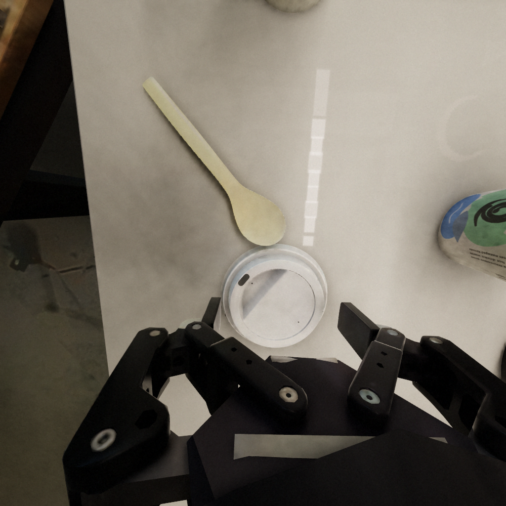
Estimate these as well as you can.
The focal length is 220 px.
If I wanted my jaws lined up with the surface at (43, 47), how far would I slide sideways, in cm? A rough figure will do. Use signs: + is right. -29
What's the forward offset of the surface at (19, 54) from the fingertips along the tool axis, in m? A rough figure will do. 0.16
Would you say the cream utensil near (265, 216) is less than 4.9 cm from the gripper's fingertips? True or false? false
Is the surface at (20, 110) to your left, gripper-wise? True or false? true
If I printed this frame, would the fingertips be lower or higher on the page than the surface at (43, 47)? lower
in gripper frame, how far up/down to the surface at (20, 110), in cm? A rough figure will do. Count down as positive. -21
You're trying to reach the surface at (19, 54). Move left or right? left
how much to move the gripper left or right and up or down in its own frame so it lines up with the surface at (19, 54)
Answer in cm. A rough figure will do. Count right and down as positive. -30, -25
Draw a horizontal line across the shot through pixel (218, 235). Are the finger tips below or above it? below
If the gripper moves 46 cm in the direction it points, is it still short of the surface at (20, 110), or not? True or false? false
